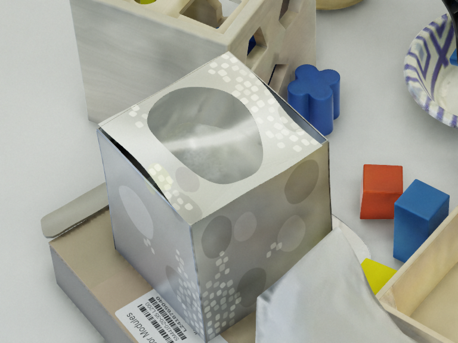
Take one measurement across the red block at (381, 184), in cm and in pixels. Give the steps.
Actual span ~ 4.1 cm
Endpoints: (381, 165), (381, 218)
Apparent span = 218 - 165 = 53 px
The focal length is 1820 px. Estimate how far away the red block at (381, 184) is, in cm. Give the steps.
Distance = focal length * actual span / apparent span = 1820 * 4.1 / 53 = 140.8 cm
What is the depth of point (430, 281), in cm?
130.9
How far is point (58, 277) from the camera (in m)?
1.333
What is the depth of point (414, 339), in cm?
123.6
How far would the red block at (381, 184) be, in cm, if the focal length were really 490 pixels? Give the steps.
Distance = focal length * actual span / apparent span = 490 * 4.1 / 53 = 37.9 cm
